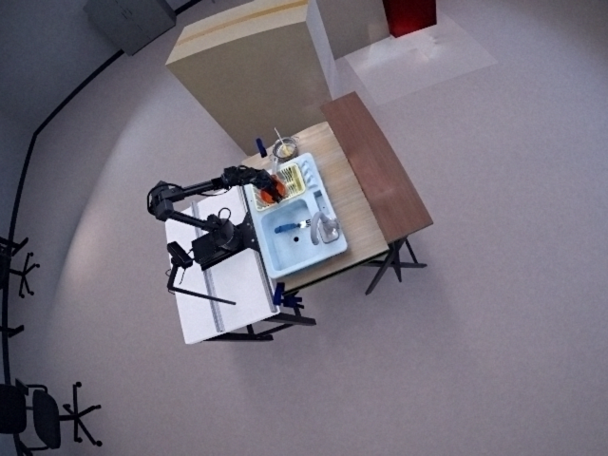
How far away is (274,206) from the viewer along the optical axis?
1.053 metres

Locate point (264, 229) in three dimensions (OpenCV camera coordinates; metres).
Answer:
(-0.134, 0.005, 1.053)

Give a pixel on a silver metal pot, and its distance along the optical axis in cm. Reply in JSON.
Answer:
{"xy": [278, 150], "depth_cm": 123.3}

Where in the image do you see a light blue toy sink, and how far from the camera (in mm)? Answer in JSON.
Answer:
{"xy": [313, 239], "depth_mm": 833}

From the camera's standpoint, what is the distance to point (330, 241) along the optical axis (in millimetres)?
942

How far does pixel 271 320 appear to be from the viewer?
3.893ft

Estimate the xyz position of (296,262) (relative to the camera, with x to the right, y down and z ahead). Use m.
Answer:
(-0.024, 0.115, 1.026)

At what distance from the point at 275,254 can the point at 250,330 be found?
0.714 metres

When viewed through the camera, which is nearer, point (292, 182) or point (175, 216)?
point (175, 216)

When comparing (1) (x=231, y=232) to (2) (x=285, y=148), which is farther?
(2) (x=285, y=148)

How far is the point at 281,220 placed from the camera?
1.094 meters

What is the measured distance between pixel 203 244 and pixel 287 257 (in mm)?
314

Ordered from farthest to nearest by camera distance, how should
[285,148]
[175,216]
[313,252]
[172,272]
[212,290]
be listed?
[285,148], [212,290], [313,252], [175,216], [172,272]

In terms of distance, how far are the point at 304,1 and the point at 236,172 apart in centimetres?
99.3

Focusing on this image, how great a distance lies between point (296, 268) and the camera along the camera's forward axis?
0.954m

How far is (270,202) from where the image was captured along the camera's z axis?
1073 millimetres

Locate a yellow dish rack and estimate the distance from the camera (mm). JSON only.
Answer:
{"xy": [299, 182], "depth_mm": 1087}

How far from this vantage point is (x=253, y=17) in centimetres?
127.0

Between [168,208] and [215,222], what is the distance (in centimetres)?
26.7

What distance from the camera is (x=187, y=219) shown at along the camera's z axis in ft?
2.918
